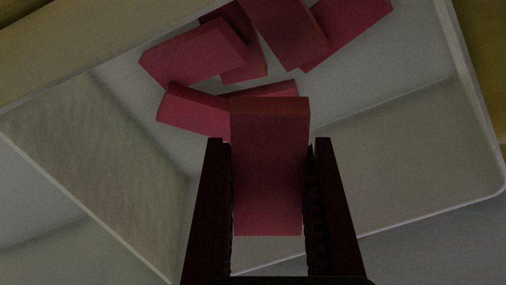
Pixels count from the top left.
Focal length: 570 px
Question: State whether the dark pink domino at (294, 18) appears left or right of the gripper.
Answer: Right

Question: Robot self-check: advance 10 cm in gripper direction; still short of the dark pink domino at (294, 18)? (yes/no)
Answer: No

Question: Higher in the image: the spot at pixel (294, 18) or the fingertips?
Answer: The spot at pixel (294, 18)

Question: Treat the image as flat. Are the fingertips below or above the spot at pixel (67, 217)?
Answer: Above

